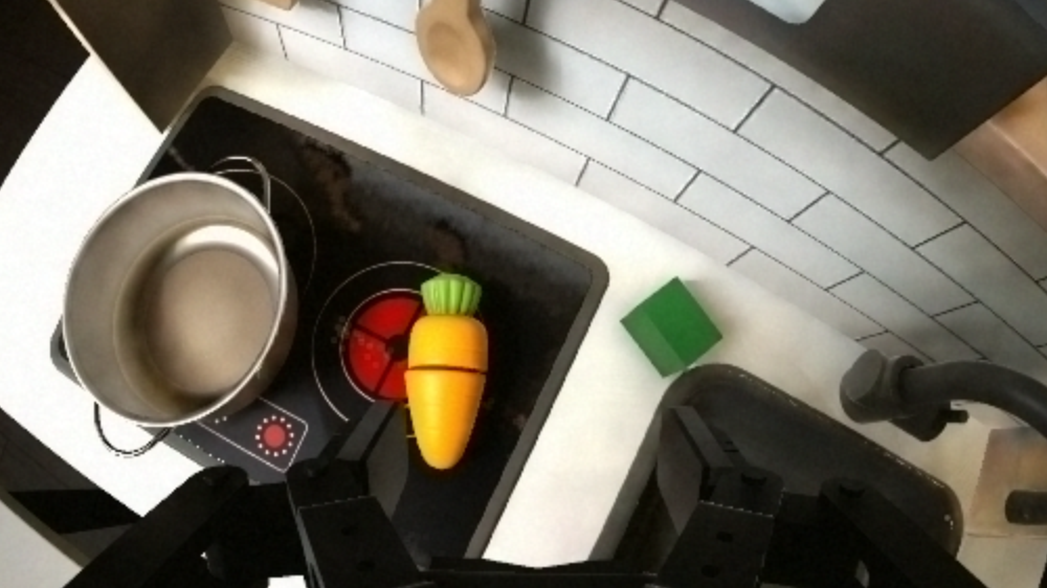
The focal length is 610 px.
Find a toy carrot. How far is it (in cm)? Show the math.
Location: (432, 392)
Endpoints: (444, 368), (444, 468)
Span in pixels = 468 − 368 = 100 px
True span ≈ 4.7 cm
Distance = focal length × true span / span in pixels = 610 × 4.7 / 100 = 28.7 cm
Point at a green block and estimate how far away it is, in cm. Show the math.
Location: (689, 327)
Endpoints: (647, 297), (695, 359)
Span in pixels = √((695 − 647)² + (359 − 297)²) = 78 px
True span ≈ 3.8 cm
Distance = focal length × true span / span in pixels = 610 × 3.8 / 78 = 29.7 cm
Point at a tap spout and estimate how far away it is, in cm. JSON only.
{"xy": [995, 388], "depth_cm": 23.4}
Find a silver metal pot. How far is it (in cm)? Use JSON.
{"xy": [151, 298], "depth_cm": 28.6}
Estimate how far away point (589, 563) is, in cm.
8.6
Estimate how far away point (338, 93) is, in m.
0.328
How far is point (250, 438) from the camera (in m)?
0.284
